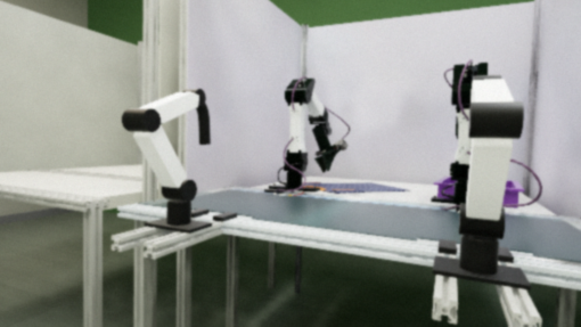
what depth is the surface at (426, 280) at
254 centimeters, roughly.

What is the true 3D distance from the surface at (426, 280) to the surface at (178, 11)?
Around 233 centimeters, point to point.

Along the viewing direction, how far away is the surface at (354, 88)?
209 centimeters or so.

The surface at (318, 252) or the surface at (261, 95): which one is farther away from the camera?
The surface at (318, 252) lies farther out.

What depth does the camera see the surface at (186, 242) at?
Maybe 76 centimeters.

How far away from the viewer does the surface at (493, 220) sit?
About 53 centimeters.

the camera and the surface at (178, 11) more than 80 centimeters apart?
Yes

